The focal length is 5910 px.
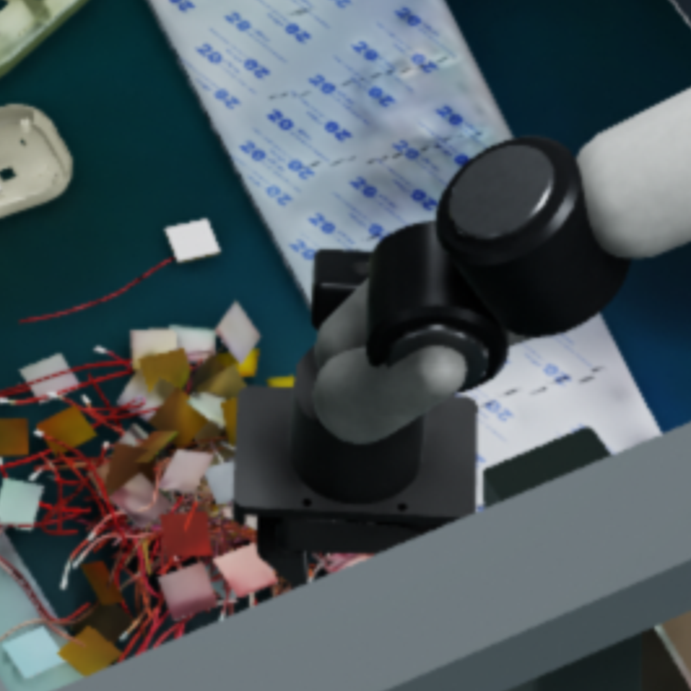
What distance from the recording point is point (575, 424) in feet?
8.804

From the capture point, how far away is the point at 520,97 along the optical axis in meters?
2.815

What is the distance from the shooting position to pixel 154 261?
274.4 cm

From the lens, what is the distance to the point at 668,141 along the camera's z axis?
2.339 metres

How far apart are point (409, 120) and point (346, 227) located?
7.2cm

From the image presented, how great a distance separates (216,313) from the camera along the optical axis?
2.726 metres

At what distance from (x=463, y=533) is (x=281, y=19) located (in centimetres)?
106.9

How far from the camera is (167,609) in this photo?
8.589 ft

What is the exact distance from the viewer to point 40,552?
263.7cm

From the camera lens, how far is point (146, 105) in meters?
2.803

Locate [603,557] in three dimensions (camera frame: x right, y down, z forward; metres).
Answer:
(0.078, 0.064, 1.781)

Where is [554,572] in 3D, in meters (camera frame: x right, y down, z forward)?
(0.063, 0.068, 1.777)

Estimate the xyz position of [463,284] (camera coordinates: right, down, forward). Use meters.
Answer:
(0.048, -0.025, 2.390)

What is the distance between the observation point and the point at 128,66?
9.246 feet

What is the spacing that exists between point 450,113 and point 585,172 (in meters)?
0.448
